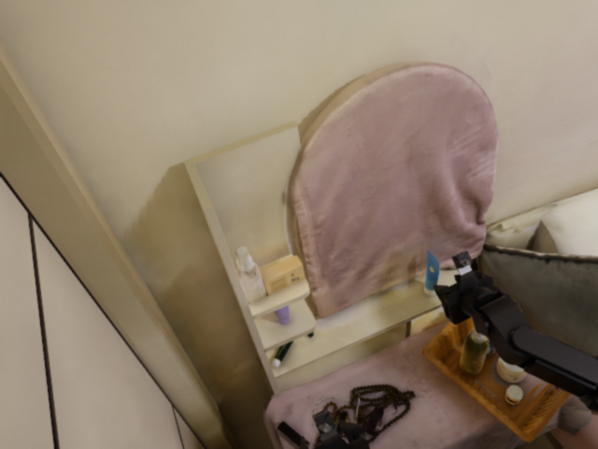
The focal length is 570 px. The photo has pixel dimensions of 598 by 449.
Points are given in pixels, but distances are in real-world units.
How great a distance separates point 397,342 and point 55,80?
0.93 m

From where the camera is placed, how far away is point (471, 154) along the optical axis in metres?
1.05

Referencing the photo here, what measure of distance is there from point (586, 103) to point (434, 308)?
54.0cm

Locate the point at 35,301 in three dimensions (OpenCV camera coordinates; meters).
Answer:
(-0.282, 0.083, 0.605)

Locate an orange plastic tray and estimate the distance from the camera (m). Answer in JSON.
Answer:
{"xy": [447, 344], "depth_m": 1.266}

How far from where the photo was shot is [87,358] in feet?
2.33

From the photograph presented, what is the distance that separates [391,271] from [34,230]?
76.8 cm

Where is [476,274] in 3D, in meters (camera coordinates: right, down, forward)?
(0.349, 0.098, 1.113)

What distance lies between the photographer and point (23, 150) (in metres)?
0.66

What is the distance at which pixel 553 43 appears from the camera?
1.03 m

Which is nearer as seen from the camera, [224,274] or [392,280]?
[224,274]

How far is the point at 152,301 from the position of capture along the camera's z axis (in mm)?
1032

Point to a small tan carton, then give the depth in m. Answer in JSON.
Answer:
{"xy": [285, 275], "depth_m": 1.003}

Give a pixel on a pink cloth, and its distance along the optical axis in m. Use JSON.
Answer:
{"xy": [352, 180], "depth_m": 0.972}

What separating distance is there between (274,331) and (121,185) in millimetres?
436

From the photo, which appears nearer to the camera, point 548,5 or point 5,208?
point 5,208

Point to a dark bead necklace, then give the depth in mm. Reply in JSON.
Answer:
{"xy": [392, 397], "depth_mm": 1228}

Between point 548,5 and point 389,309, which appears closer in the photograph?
point 548,5

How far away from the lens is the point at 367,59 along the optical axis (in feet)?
2.89

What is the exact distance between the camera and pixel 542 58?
104.6cm

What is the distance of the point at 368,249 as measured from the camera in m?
1.14

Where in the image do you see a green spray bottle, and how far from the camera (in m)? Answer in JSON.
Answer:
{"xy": [473, 360], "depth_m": 1.185}
